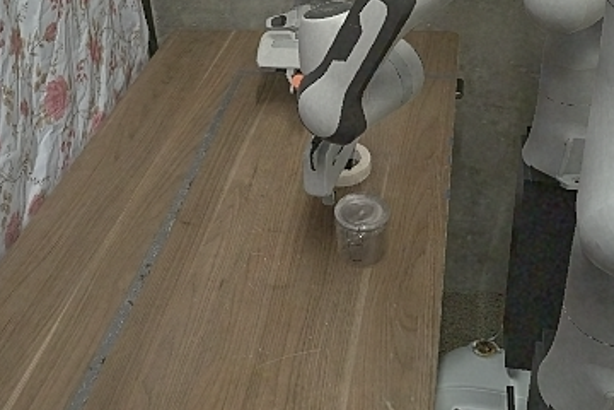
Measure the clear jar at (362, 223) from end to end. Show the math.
Real span ≈ 11.8 cm
Edges: (362, 191), (362, 268)
Span in pixels = 268 - 191 = 77 px
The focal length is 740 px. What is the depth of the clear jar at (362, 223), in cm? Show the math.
Distance = focal length * real span / span in pixels = 740 * 11.8 / 77 = 113.4 cm
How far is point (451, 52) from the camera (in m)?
1.697
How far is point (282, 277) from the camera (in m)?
1.168
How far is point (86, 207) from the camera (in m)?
1.393
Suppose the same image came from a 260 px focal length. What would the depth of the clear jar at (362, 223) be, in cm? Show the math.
Distance = focal length * real span / span in pixels = 260 * 11.8 / 77 = 39.8 cm
